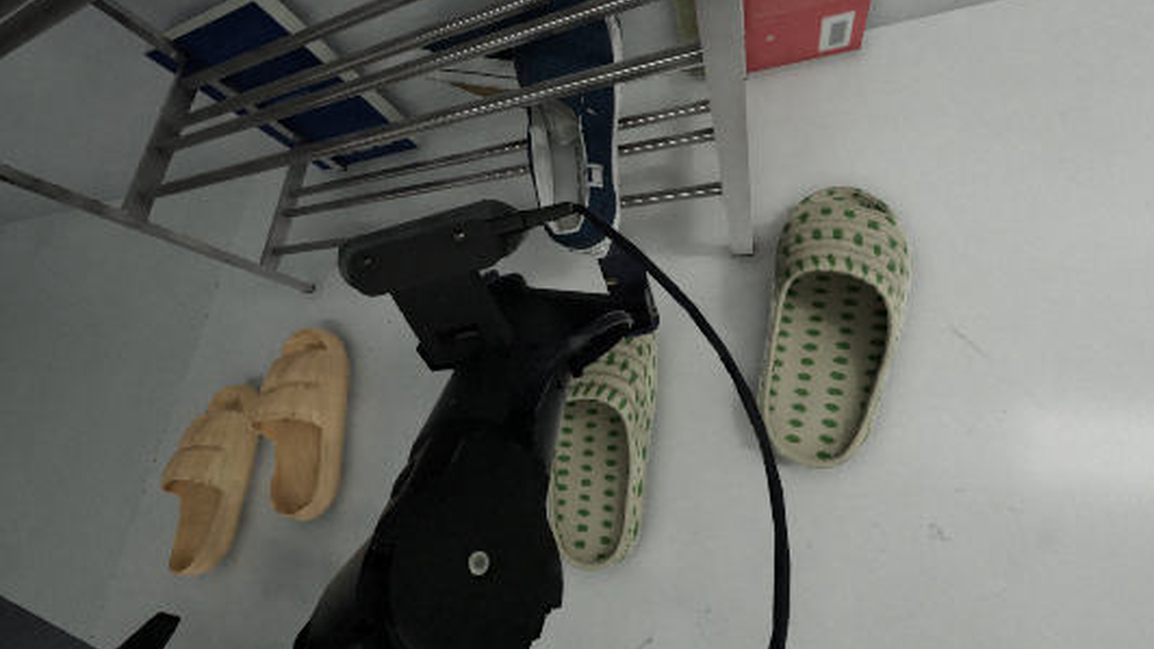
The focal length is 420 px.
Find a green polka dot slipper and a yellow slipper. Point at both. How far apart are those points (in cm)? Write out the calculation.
Green polka dot slipper: pixel (834, 400), depth ≈ 34.2 cm
Yellow slipper: pixel (289, 404), depth ≈ 50.5 cm
Difference in the image plane ≈ 57.0 cm
Depth difference = 50.5 − 34.2 = 16.3 cm
Total distance = √(difference in the image plane² + depth difference²) = √(57.0² + 16.3²) = 59.3 cm
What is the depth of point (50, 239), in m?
1.089
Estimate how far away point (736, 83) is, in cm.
22.8
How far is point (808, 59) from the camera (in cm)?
45.8
